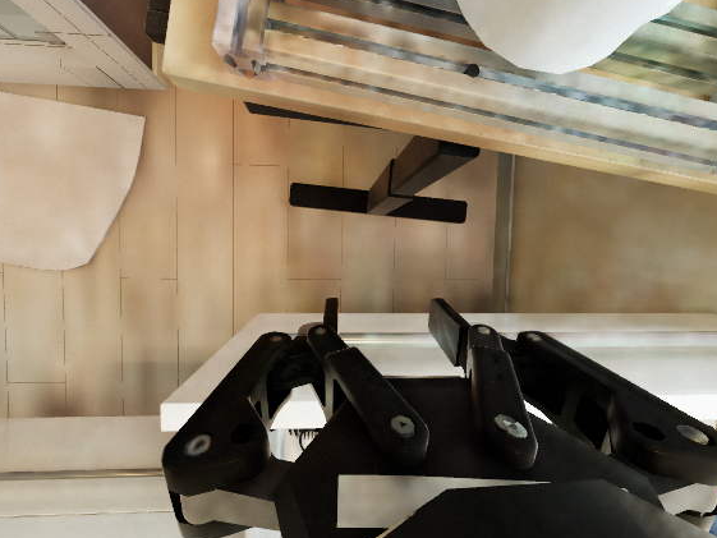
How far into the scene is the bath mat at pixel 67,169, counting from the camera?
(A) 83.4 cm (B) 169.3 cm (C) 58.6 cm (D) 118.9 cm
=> A
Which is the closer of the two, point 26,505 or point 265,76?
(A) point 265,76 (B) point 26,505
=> A
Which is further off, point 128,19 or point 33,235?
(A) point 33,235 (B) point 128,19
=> A
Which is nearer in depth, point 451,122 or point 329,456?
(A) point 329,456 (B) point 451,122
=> A
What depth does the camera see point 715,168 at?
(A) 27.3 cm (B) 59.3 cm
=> A
